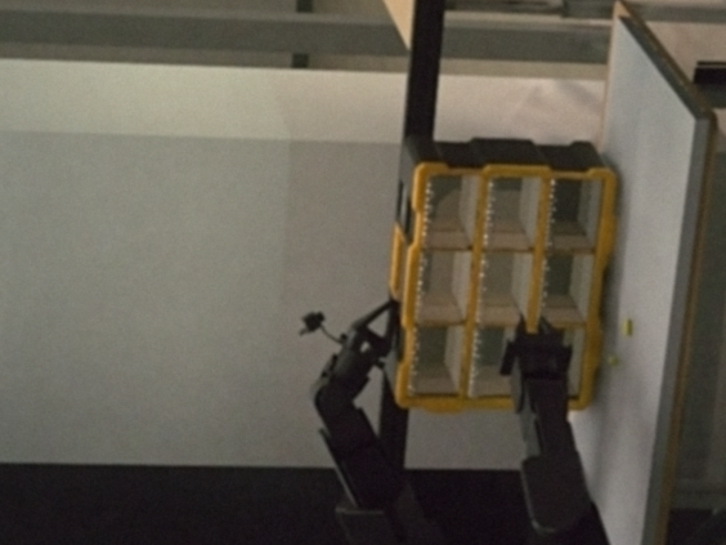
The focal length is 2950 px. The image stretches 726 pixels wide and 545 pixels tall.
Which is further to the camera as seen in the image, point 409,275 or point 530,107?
point 530,107

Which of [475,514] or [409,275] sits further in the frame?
[475,514]

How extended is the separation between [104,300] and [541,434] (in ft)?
6.38

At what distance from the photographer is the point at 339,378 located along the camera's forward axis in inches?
176.85

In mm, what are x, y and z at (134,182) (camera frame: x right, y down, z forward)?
(-459, -181, 5934)

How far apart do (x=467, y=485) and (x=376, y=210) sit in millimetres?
664

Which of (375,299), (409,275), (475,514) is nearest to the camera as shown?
(409,275)

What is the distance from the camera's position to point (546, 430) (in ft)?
13.83

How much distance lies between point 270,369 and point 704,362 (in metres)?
0.92

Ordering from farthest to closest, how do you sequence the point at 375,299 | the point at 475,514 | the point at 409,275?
the point at 375,299, the point at 475,514, the point at 409,275

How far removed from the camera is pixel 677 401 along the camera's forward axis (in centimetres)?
422.0

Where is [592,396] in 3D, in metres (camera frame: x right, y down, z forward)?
(0.359, 0.193, 4.610)

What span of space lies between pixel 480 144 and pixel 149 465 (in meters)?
1.32

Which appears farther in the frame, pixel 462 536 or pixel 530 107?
pixel 530 107

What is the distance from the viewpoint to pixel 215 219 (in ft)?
19.61

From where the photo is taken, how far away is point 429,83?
5310 mm

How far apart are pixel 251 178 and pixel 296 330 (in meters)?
0.34

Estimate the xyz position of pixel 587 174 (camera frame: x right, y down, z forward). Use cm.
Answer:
(33.8, -14.7, 445.0)

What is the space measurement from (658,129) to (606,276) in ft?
1.18

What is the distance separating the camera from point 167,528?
562.9 cm

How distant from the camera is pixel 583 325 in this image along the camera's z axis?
455.0 cm

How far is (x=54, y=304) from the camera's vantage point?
5978 mm

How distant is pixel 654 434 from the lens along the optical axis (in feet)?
13.88
